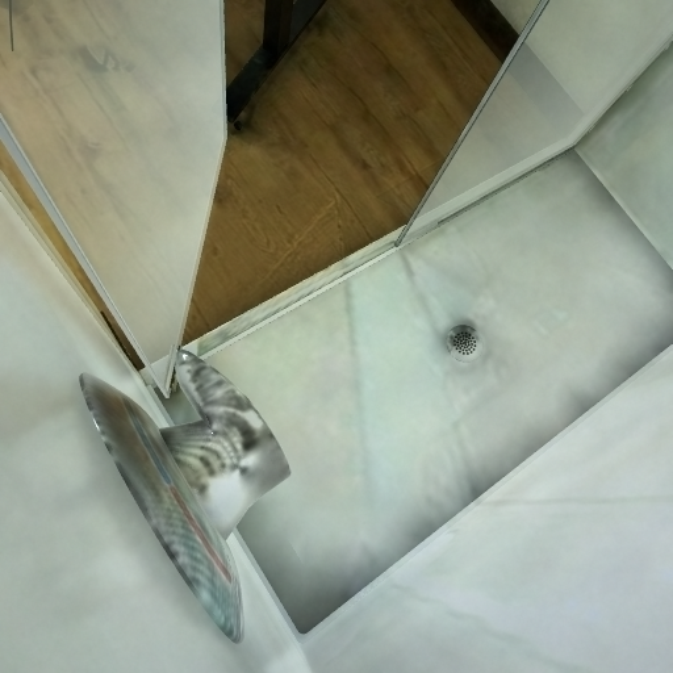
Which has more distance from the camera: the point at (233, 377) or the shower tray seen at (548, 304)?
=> the shower tray seen at (548, 304)
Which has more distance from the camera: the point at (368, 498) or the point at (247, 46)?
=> the point at (247, 46)
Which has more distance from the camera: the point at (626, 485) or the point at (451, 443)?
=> the point at (451, 443)
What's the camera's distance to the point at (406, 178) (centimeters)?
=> 166 centimeters
